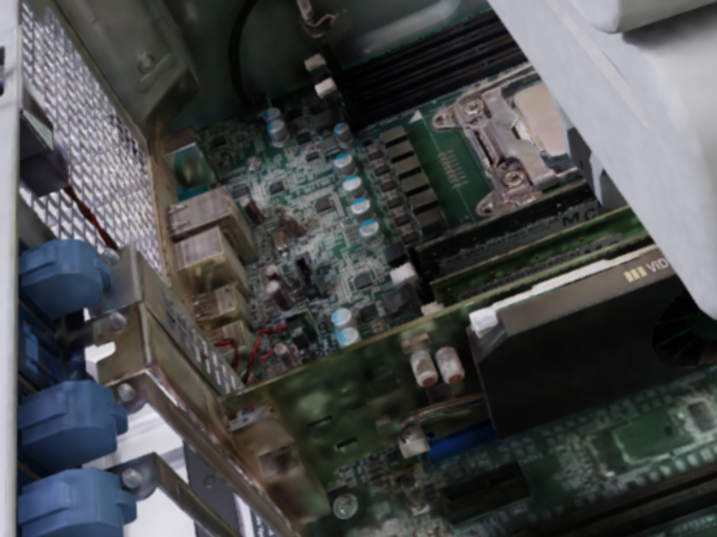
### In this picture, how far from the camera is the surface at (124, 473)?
6.5 inches

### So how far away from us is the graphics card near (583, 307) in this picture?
8.1 inches

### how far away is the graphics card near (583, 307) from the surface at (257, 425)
3.4 inches

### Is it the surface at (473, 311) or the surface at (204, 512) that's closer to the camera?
the surface at (204, 512)

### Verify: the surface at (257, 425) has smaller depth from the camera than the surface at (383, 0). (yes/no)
yes

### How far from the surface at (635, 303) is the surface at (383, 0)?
9.2 inches

